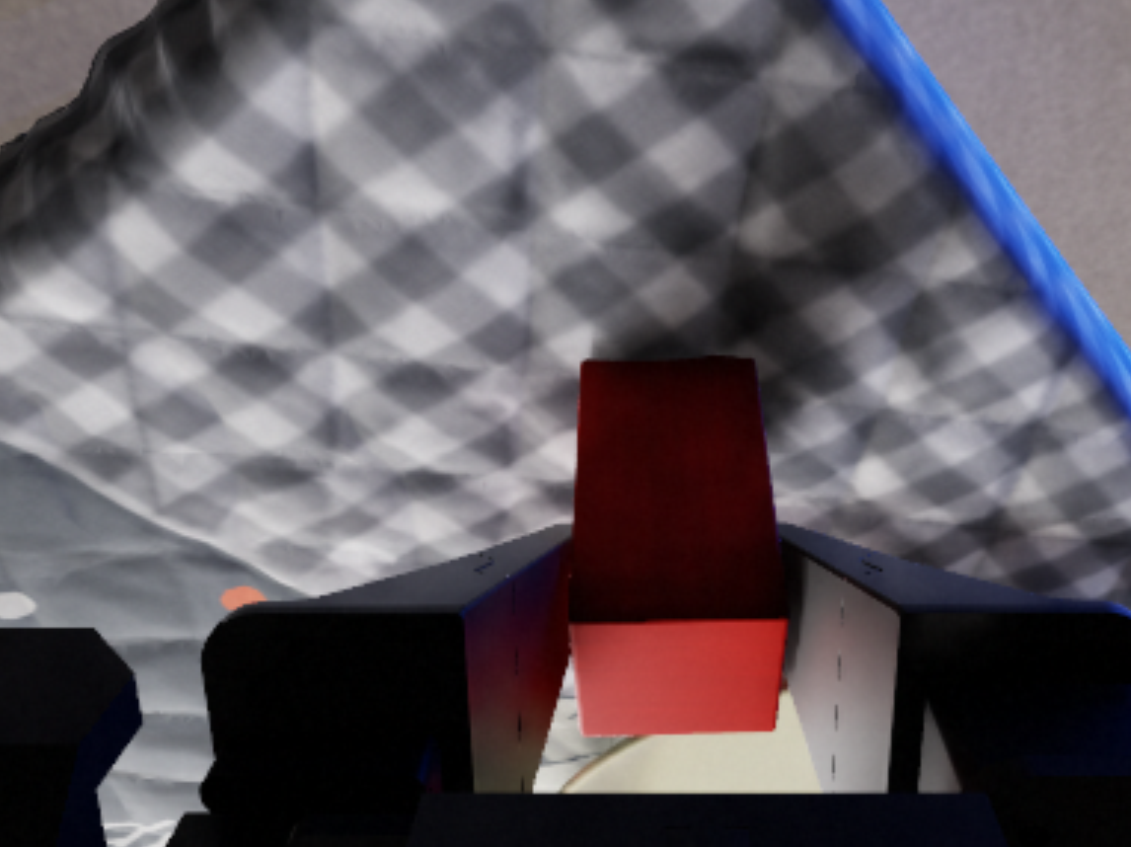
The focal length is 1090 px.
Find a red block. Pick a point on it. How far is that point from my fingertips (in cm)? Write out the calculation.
Where the fingertips would meet: at (681, 544), depth ≈ 19.1 cm
Red block: at (643, 599), depth ≈ 15.8 cm
Ahead = object depth - fingertip depth = 15.8 - 19.1 = -3.3 cm
Right of the fingertips ≈ -0.6 cm
Down from the fingertips ≈ 0.2 cm
Total distance = √(ahead² + right² + down²) = √((-3.3)² + (-0.6)² + 0.2²) = 3.4 cm
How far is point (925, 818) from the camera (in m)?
0.090
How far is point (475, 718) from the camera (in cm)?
12.3
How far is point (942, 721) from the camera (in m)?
0.114
